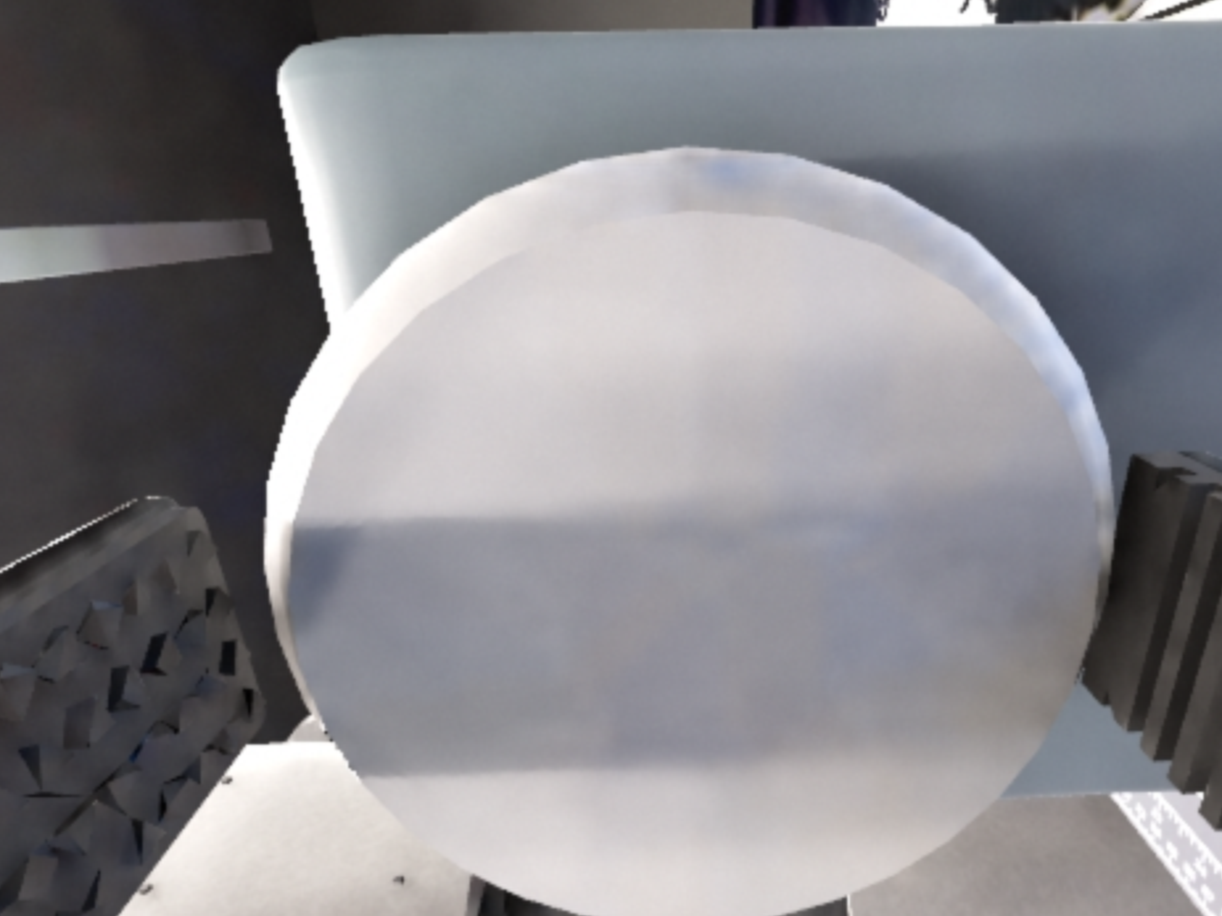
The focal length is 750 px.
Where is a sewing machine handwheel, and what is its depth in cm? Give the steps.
Position in the image: (750, 463)
Opposite edges: (348, 765), (1039, 304)
Size in the image = √((1039 - 348)² + (765 - 304)²) = 831 px
Real size ≈ 6.7 cm
Distance = focal length × real size / size in the image = 750 × 6.7 / 831 = 6.0 cm
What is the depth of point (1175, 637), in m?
0.062
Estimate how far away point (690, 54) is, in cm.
7.9
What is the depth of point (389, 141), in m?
0.081
